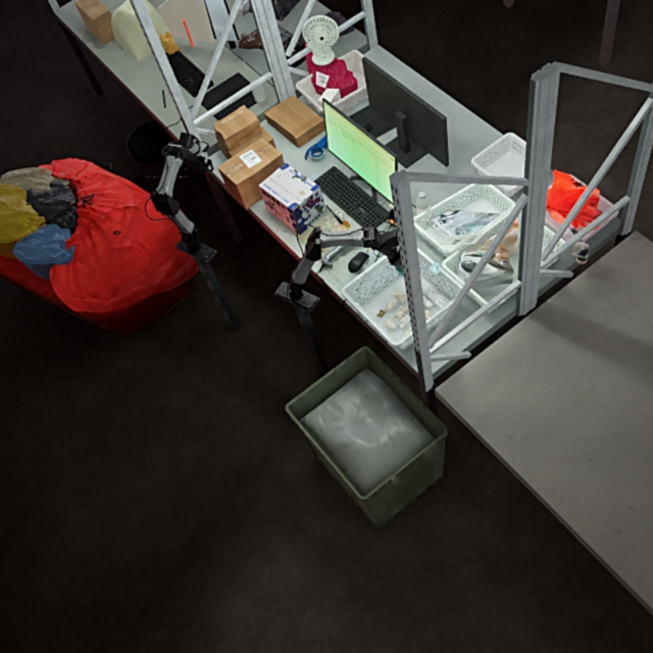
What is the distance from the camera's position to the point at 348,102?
4.268 metres

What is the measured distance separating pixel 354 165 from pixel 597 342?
142.3 centimetres

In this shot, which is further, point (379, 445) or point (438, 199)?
point (438, 199)

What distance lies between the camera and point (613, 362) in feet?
10.779

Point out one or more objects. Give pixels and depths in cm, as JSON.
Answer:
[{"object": "brown parcel box", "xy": [303, 117], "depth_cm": 421.7}, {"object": "cardboard case", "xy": [291, 208], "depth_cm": 375.3}, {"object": "black computer monitor", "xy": [364, 154], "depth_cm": 375.0}, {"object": "white plastic basket", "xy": [379, 303], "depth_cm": 362.4}, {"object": "bin", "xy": [420, 483], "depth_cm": 377.1}]

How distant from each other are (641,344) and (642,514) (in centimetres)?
72.7

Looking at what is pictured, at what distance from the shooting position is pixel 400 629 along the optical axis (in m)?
3.593

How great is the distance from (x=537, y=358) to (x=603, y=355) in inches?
10.51

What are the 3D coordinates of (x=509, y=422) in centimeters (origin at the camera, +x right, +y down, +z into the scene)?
(73.8, 38.9, 322.6)

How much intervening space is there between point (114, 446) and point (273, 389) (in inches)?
35.89

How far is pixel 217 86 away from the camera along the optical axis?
14.988ft

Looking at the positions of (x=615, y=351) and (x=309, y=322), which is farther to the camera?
(x=309, y=322)

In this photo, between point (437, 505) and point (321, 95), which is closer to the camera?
point (437, 505)

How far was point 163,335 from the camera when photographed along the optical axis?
464.6 centimetres

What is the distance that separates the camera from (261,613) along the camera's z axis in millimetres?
3730

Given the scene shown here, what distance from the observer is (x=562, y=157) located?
15.851ft

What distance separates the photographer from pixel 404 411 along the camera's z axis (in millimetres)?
3636

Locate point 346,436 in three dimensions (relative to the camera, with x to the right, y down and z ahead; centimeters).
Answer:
(8.8, 48.8, 355.7)
